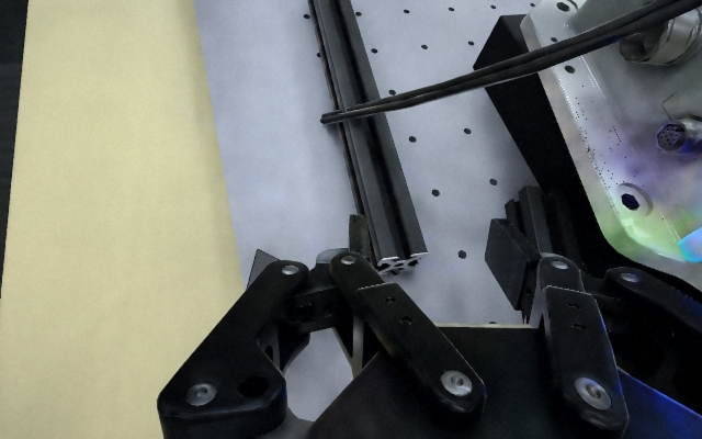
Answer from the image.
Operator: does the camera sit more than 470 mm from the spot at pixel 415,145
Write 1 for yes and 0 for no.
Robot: 0
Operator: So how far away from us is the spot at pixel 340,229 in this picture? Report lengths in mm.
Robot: 214 mm
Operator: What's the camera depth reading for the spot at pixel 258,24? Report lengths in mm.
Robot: 279 mm
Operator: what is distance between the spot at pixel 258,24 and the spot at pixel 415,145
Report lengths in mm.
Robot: 148 mm
